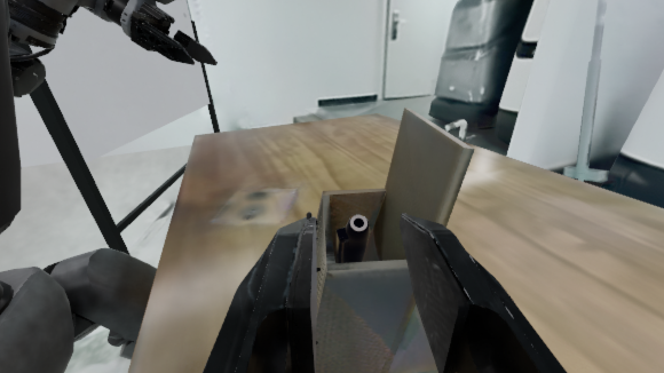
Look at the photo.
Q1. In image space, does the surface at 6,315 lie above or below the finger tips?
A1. below

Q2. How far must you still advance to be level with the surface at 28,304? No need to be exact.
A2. 8 cm

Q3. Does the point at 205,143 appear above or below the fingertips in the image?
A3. above

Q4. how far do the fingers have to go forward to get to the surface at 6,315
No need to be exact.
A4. 6 cm

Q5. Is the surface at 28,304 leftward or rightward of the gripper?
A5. left

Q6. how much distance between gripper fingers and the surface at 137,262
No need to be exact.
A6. 42 cm

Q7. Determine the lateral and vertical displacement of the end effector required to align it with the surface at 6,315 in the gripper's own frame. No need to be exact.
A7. left 28 cm, then down 13 cm

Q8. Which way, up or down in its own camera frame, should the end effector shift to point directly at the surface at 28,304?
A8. down

